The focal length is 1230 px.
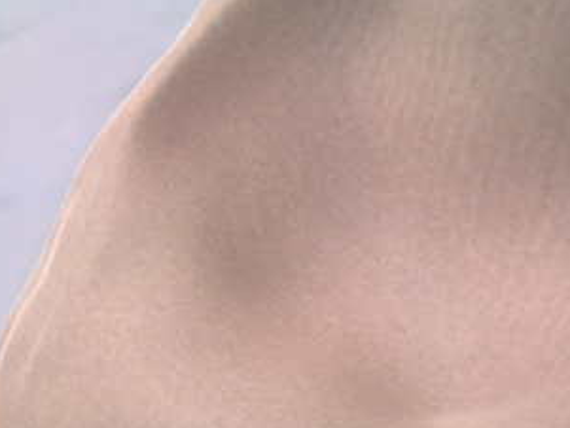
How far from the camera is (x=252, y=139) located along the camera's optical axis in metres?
0.282

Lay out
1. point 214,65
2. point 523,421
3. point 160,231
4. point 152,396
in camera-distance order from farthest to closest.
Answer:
point 214,65
point 160,231
point 152,396
point 523,421

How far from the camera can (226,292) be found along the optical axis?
0.255 meters

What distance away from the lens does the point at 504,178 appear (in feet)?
0.862

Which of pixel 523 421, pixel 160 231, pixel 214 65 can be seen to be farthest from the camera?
pixel 214 65

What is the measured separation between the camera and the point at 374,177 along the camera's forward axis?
282 millimetres

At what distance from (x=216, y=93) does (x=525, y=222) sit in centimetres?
7.4

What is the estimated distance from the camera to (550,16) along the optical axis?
0.255 metres

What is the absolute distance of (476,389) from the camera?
0.788 ft

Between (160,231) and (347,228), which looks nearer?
(160,231)

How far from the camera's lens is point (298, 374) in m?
0.237

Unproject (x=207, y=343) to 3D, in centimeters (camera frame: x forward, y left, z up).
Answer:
(23.9, 1.5, -2.5)

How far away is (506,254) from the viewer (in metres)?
0.260

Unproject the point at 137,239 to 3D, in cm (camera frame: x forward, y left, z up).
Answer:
(25.5, 3.1, -0.5)

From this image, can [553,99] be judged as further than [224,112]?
No

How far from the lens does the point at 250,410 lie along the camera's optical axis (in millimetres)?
224

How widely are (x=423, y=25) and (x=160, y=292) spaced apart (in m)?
0.084

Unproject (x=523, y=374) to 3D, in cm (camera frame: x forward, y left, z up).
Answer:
(23.3, -4.4, -3.0)

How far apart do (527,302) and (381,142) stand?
0.054 metres

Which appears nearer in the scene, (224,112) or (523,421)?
(523,421)

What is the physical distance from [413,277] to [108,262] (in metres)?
0.067

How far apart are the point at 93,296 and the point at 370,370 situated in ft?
0.191

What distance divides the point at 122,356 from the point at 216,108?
0.069 m
